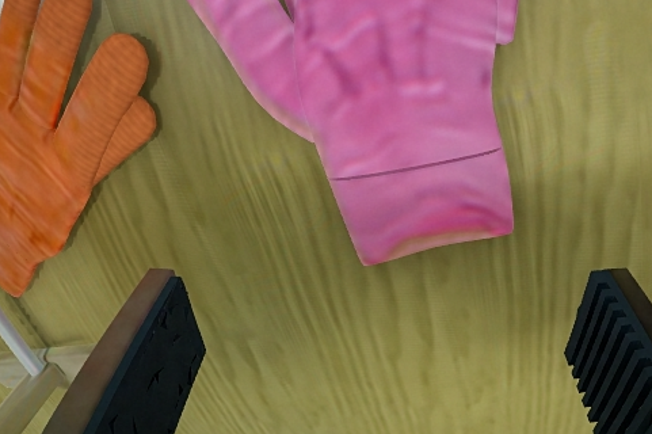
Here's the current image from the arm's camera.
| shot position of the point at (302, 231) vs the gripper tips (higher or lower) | Higher. |
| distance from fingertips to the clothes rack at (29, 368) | 270 millimeters. |
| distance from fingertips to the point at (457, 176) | 70 millimeters. |
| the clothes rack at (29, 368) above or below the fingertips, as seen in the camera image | Below. |
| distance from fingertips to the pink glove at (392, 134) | 68 millimeters. |
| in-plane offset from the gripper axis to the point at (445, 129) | 18 millimeters right / 17 millimeters up. |
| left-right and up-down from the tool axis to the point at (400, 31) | 3 millimeters right / 47 millimeters up. |
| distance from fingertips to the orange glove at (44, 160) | 168 millimeters. |
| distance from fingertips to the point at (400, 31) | 83 millimeters. |
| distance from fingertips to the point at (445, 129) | 71 millimeters. |
